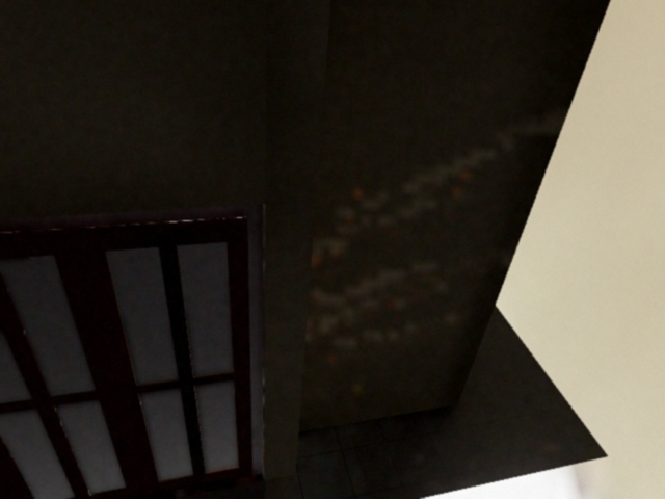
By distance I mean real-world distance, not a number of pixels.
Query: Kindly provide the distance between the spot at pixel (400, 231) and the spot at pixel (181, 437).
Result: approx. 4.2 ft
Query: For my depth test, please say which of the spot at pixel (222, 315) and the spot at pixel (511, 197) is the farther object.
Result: the spot at pixel (511, 197)
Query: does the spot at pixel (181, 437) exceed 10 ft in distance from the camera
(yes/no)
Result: no
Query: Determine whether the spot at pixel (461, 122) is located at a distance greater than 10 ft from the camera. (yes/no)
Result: no
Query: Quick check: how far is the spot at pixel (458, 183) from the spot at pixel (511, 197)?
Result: approx. 1.1 ft
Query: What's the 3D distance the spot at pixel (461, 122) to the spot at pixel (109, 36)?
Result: approx. 4.8 ft
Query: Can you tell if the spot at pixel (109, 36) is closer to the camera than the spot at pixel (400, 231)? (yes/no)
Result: yes
